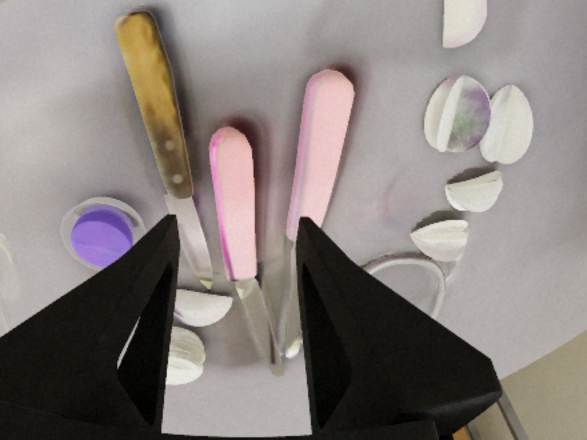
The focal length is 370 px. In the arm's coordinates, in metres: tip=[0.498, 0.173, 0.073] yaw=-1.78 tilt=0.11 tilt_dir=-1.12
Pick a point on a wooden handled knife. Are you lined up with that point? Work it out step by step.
Wooden handled knife: pixel (150, 52)
Going straight down, the gripper lands at: (226, 114)
Gap right in the picture ≈ -0.037 m
Gap up in the picture ≈ 0.039 m
Picture right, in the arm's axes = (cos(yaw), sin(yaw)) = (cos(-1.78), sin(-1.78)) = (-0.208, -0.978)
Picture up, in the arm's axes = (-sin(yaw), cos(yaw)) = (0.978, -0.208)
Move = gap right × picture right + gap up × picture up = -0.037 × (-0.208, -0.978) + 0.039 × (0.978, -0.208) = (0.046, 0.028) m
Goal = tip + move = (0.498, 0.173) + (0.046, 0.028) = (0.544, 0.201) m
Length of the move = √(0.046² + 0.028²) = 0.054 m
Lined up (within 0.02 m)? 0.054 ≥ 0.02, so no
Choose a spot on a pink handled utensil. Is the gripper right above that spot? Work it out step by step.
Pink handled utensil: pixel (324, 110)
Going straight down, the gripper lands at: (226, 114)
Gap right in the picture ≈ 0.051 m
Gap up in the picture ≈ 0.009 m
Picture right, in the arm's axes = (cos(yaw), sin(yaw)) = (cos(-1.78), sin(-1.78)) = (-0.208, -0.978)
Picture up, in the arm's axes = (-sin(yaw), cos(yaw)) = (0.978, -0.208)
Move = gap right × picture right + gap up × picture up = 0.051 × (-0.208, -0.978) + 0.009 × (0.978, -0.208) = (-0.002, -0.052) m
Goal = tip + move = (0.498, 0.173) + (-0.002, -0.052) = (0.496, 0.121) m
Length of the move = √((-0.002)² + (-0.052)²) = 0.052 m
Lined up (within 0.02 m)? 0.052 ≥ 0.02, so no
